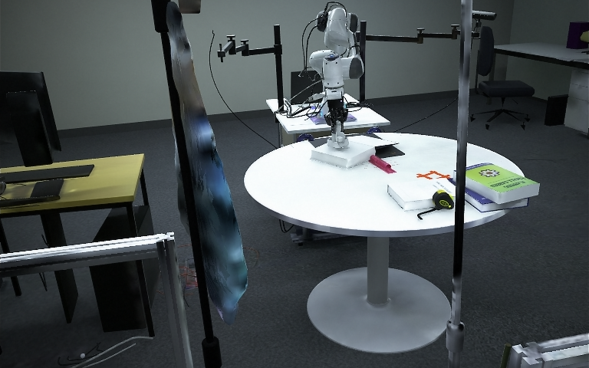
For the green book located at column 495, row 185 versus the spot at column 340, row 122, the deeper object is the spot at column 340, row 122.
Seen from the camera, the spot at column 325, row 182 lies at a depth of 2.09m.
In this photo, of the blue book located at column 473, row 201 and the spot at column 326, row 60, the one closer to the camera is the blue book located at column 473, row 201.
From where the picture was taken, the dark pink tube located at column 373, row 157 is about 2.29m away.
